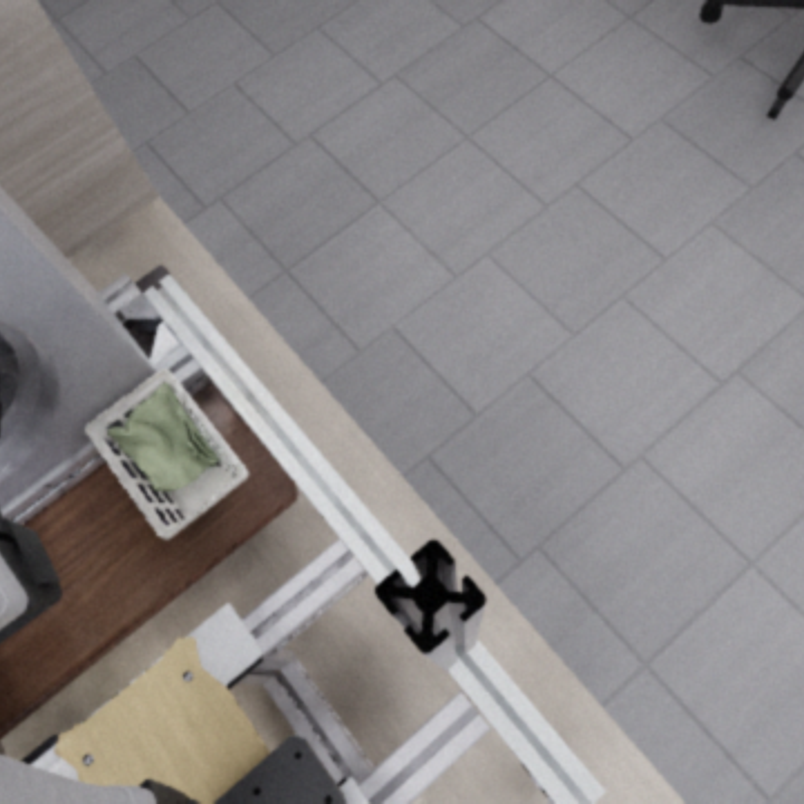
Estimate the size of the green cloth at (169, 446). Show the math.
Physical size ~ 9.3 cm
Edge pixels: (136, 407), (196, 478)
Size in pixels = sqrt((196 - 136)**2 + (478 - 407)**2) = 93 px
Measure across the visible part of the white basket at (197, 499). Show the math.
Physical size ~ 10.2 cm
Edge pixels: (123, 485), (209, 420)
Size in pixels = sqrt((209 - 123)**2 + (485 - 420)**2) = 108 px
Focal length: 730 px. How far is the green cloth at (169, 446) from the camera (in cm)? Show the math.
Distance from the camera = focal length * physical size / size in pixels = 730 * 9.3 / 93 = 73.0 cm
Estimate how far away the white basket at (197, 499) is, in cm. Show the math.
Distance from the camera = focal length * physical size / size in pixels = 730 * 10.2 / 108 = 68.9 cm
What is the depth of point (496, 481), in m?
1.594
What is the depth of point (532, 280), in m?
1.768
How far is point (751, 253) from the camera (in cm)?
174.2
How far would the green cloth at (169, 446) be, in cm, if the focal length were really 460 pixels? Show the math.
Distance from the camera = focal length * physical size / size in pixels = 460 * 9.3 / 93 = 46.0 cm
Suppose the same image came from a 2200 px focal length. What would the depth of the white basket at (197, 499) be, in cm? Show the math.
Distance from the camera = focal length * physical size / size in pixels = 2200 * 10.2 / 108 = 207.8 cm
